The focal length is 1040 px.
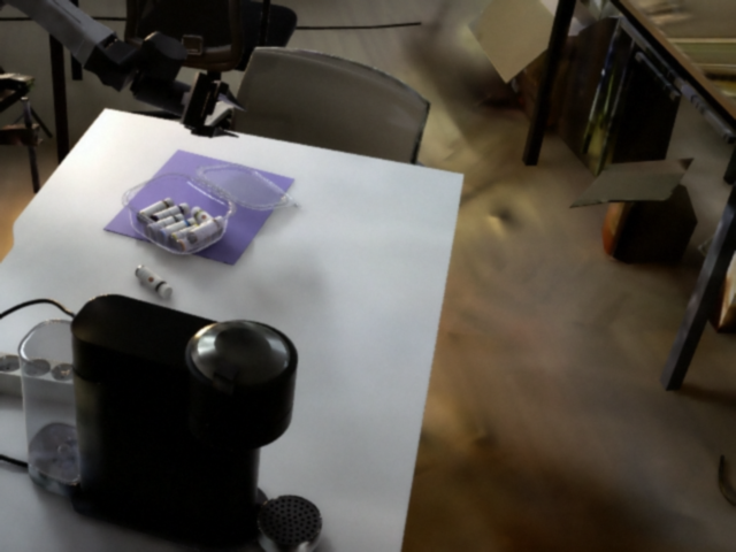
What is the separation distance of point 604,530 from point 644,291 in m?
1.02

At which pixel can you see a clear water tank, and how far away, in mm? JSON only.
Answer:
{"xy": [47, 381], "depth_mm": 1293}

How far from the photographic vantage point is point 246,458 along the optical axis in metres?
1.30

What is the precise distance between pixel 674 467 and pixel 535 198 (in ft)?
4.12

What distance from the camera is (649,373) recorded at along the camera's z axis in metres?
2.94

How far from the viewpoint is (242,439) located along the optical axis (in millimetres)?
1236

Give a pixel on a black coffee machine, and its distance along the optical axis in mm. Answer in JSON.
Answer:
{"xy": [143, 432], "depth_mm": 1295}

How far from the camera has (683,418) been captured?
2.80 metres

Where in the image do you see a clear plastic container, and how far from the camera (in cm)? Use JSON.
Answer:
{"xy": [265, 198], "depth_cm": 202.6}

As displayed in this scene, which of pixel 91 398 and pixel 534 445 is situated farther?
pixel 534 445

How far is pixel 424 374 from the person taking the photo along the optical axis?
5.584 feet

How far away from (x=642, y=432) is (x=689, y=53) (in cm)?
100.6

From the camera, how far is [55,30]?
1.74 m

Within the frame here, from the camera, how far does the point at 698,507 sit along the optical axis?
2.55 m

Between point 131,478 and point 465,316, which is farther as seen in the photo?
point 465,316

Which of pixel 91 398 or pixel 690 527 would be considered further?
pixel 690 527

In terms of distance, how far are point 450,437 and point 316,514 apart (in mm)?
1276

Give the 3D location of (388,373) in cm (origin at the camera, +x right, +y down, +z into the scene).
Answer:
(3.3, 15.9, 169.4)

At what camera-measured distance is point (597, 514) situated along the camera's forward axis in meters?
2.49

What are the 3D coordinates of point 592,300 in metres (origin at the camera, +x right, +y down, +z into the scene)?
(0.692, 0.076, 3.184)
